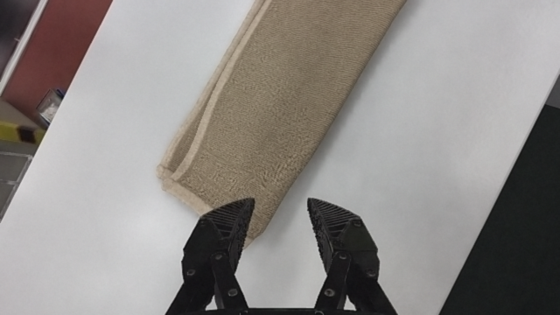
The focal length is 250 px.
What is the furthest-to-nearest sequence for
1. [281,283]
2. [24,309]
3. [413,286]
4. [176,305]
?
[24,309] > [281,283] > [413,286] > [176,305]

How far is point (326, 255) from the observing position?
0.478ft

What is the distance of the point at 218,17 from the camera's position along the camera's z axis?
1.140 feet

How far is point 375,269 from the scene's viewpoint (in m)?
0.119

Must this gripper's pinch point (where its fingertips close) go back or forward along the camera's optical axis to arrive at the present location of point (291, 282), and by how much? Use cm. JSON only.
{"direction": "forward", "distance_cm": 4.5}

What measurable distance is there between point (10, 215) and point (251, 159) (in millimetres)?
453

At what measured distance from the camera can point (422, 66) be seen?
0.832 ft

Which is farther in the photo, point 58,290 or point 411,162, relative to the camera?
point 58,290

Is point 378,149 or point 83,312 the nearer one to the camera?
point 378,149

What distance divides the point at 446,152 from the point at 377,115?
0.072 m

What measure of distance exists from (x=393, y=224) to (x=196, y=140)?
0.796 feet

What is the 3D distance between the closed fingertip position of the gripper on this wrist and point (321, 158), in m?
0.080

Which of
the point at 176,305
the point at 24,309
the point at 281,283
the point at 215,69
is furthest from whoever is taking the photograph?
the point at 24,309

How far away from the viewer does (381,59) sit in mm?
267

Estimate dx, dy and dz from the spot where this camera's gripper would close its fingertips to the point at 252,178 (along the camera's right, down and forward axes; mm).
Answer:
(-31, -15, 56)

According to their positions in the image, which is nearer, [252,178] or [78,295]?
[252,178]

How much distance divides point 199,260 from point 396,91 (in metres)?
0.240

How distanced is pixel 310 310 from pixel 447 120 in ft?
0.763

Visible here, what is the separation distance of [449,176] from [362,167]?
3.00 inches

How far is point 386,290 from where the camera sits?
0.232 metres

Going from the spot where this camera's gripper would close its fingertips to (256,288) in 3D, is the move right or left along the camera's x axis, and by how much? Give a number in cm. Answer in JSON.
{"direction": "left", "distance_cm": 2.6}

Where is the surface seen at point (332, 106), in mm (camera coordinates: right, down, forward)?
(54, -53, 261)

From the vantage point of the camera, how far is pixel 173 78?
1.165 ft

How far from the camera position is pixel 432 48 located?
253mm

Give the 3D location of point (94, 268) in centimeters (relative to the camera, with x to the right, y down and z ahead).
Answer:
(-25.7, 15.3, 34.5)

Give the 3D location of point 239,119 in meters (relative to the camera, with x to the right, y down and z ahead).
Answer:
(-0.048, -0.045, 0.298)

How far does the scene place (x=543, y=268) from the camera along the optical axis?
1.780 feet
